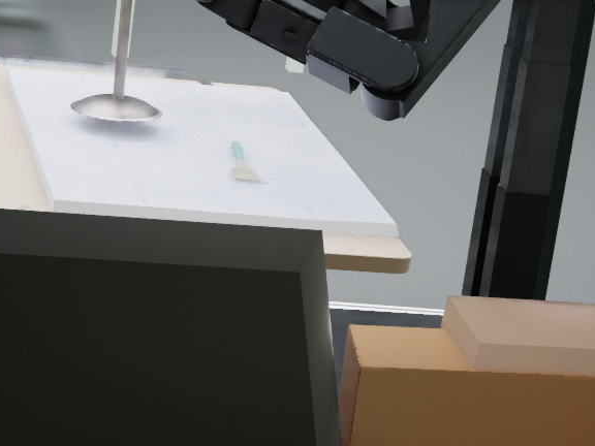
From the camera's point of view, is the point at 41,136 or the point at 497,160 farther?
the point at 497,160

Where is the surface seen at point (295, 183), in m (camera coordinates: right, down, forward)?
(-0.002, -0.061, 3.514)

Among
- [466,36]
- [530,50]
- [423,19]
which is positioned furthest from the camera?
[423,19]

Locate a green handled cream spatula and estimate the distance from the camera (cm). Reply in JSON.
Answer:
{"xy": [239, 153], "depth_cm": 360.6}

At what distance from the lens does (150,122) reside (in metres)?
3.756

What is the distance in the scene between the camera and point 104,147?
3566 millimetres

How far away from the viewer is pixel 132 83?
13.147 feet

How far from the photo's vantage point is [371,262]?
326.6cm

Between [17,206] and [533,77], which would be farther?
[533,77]

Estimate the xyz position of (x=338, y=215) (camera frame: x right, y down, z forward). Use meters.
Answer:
(0.060, -0.011, 3.373)

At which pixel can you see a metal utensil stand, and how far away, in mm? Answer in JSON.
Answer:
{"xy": [138, 108], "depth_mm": 3661}

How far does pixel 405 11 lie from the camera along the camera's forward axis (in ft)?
13.478

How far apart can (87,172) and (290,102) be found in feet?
2.298

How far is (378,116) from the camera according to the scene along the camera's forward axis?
137.64 inches

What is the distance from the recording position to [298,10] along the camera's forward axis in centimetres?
348.3

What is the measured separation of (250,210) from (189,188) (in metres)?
0.119

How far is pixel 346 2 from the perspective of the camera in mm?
4045

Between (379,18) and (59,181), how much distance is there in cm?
92.1

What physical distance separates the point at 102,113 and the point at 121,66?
0.086 metres
